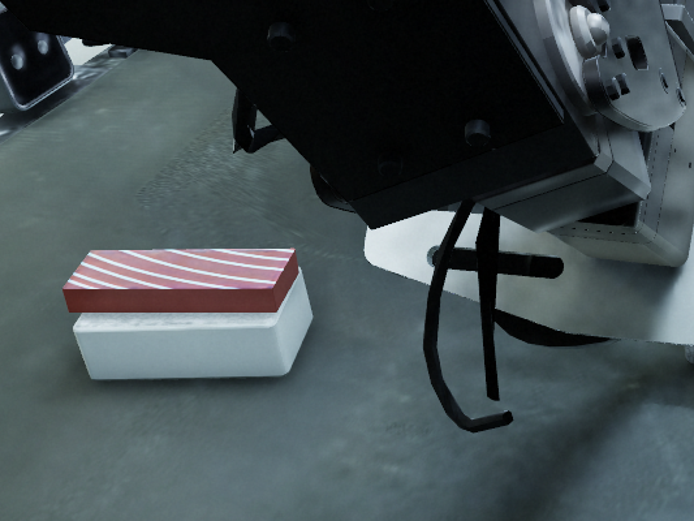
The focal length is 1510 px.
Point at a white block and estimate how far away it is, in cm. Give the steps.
Location: (224, 335)
Edges: (86, 365), (312, 317)
Span in pixels = √((312 - 86)² + (365 - 317)²) = 231 px
True span ≈ 7.8 cm
Distance from the camera = focal length · true span / span in pixels = 1510 · 7.8 / 231 = 51.0 cm
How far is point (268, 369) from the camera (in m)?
0.501
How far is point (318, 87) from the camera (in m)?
0.235
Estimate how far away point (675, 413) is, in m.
0.463
